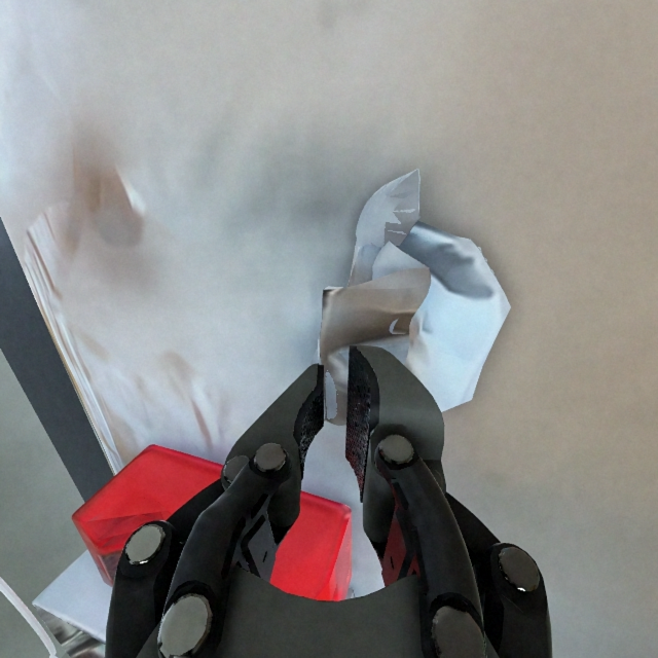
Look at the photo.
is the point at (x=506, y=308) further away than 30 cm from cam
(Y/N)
N.
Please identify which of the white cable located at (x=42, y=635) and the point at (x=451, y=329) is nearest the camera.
The point at (x=451, y=329).
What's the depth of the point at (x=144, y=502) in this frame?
23.3 cm.
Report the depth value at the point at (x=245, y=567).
6.7 cm.
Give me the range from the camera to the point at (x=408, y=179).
11.1 cm.
